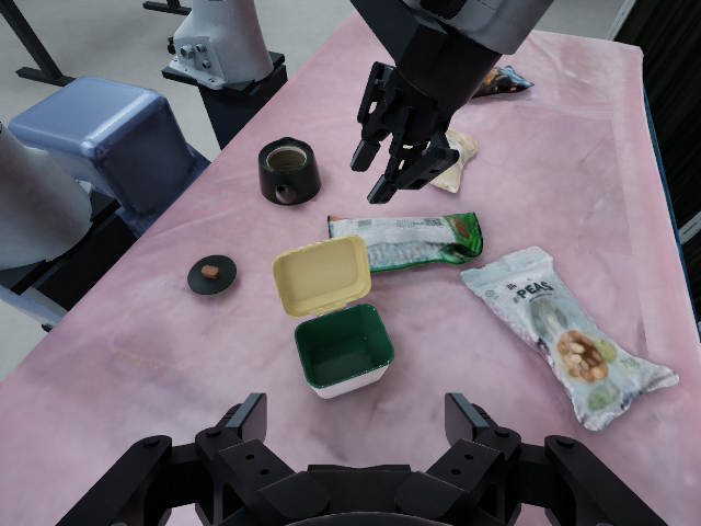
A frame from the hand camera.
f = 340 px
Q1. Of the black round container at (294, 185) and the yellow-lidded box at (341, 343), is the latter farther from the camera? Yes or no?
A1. No

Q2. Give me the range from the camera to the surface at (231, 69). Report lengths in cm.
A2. 68

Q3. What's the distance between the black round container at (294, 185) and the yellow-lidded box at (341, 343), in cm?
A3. 24

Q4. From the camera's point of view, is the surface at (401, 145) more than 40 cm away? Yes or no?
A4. No

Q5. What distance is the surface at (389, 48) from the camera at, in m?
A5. 0.22

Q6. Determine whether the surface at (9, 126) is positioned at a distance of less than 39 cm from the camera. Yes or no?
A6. No

